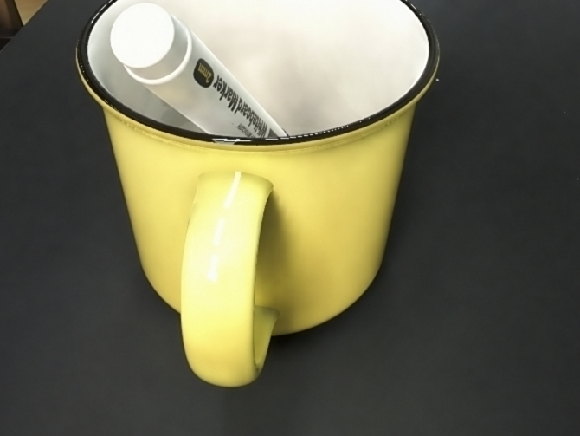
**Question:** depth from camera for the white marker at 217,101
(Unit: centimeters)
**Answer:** 14.8 centimetres.

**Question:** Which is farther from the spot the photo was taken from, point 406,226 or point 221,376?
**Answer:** Point 406,226.

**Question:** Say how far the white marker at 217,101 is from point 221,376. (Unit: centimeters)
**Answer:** 6.3 centimetres.

